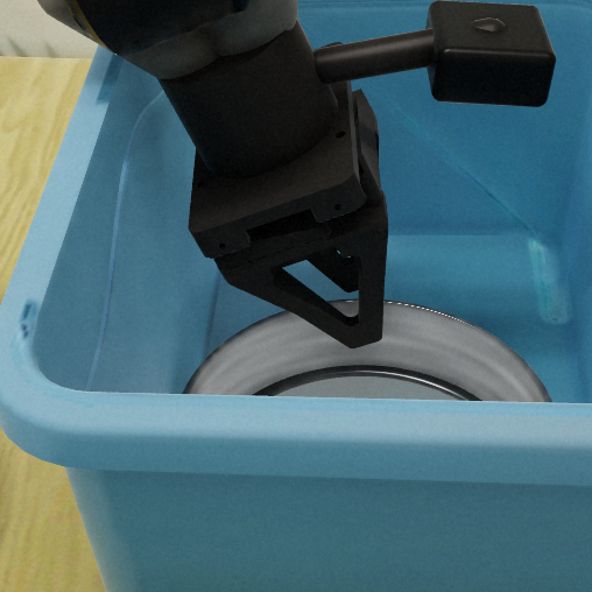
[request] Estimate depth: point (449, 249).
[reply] Approx. 642 millimetres
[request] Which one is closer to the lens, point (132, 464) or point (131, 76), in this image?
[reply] Point (132, 464)
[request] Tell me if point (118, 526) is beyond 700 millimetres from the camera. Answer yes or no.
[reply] No
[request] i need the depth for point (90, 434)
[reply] Approx. 313 millimetres
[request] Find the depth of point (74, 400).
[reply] Approx. 319 millimetres
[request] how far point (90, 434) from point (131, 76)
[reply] Approx. 187 millimetres
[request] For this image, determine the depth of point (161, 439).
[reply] Approx. 312 millimetres
